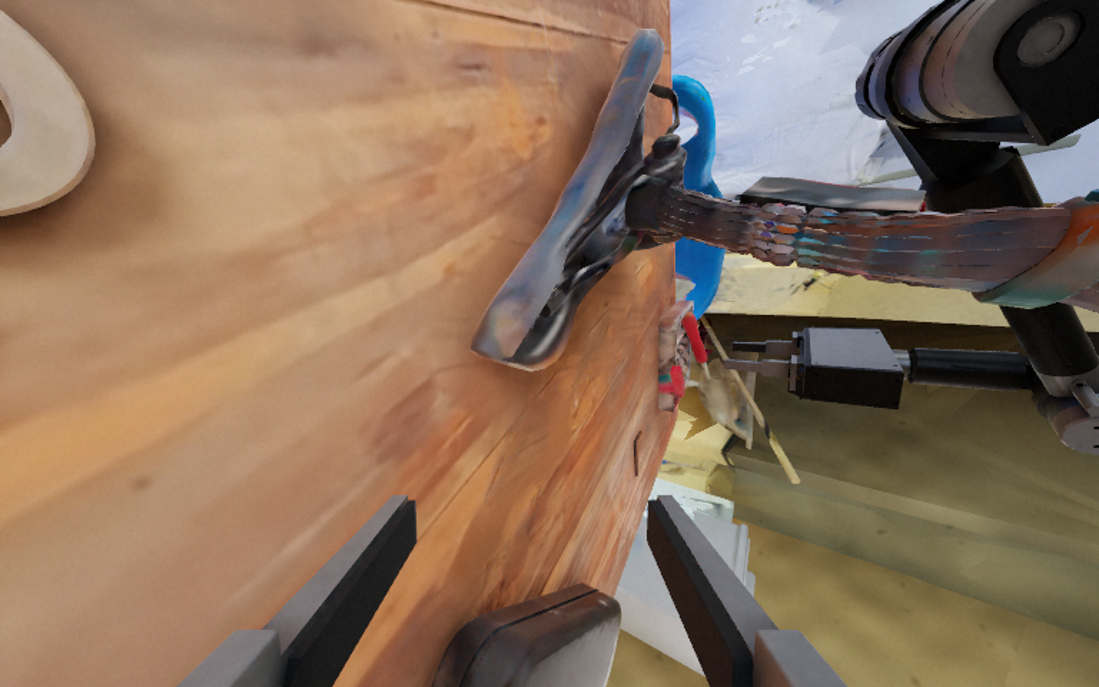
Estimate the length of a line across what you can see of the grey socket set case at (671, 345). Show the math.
Physical size: about 17.5 cm
Opposite edges: (662, 410), (678, 300)
Size in pixels = sqrt((678 - 662)^2 + (410 - 300)^2) = 111 px
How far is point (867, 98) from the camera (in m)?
0.265
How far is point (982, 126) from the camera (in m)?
0.212
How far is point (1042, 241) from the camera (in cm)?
10.8
